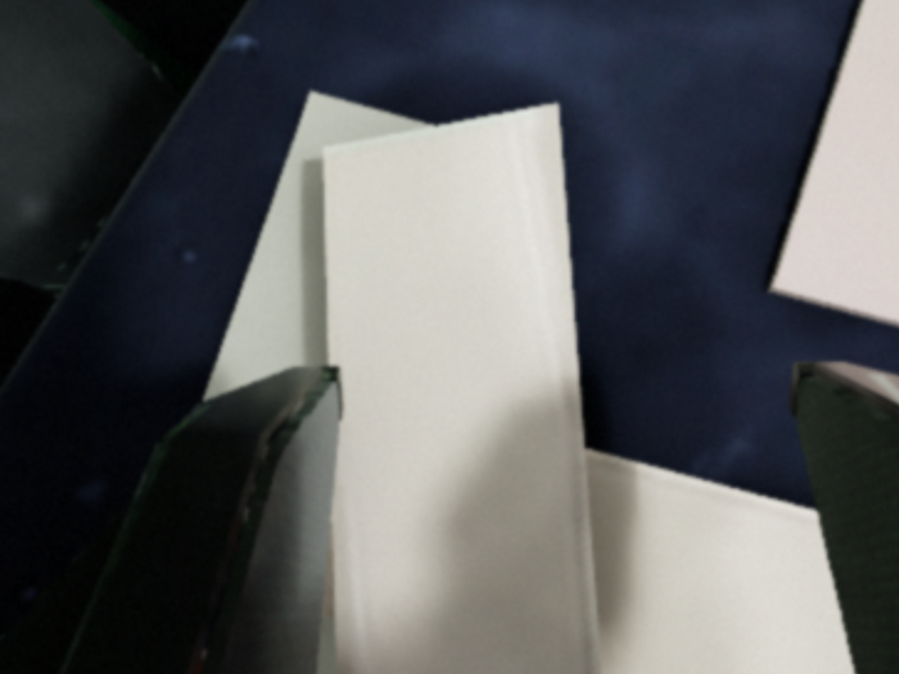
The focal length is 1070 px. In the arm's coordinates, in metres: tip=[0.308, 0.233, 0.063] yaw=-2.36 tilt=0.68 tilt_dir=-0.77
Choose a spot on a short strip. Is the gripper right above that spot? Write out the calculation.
Short strip: pixel (885, 221)
Where the gripper would land: (556, 416)
Gap right in the image ≈ 0.047 m
Gap up in the image ≈ 0.028 m
Image right, in the arm's axes = (cos(yaw), sin(yaw)) = (cos(-2.36), sin(-2.36)) = (-0.710, -0.704)
Image up, in the arm's axes = (-sin(yaw), cos(yaw)) = (0.704, -0.710)
Move = gap right * image right + gap up * image up = 0.047 * (-0.710, -0.704) + 0.028 * (0.704, -0.710) = (-0.014, -0.053) m
Goal = tip + move = (0.308, 0.233) + (-0.014, -0.053) = (0.294, 0.180) m
Length of the move = sqrt((-0.014)^2 + (-0.053)^2) = 0.055 m
Lined up (within 0.02 m)? 0.055 >= 0.02, so no
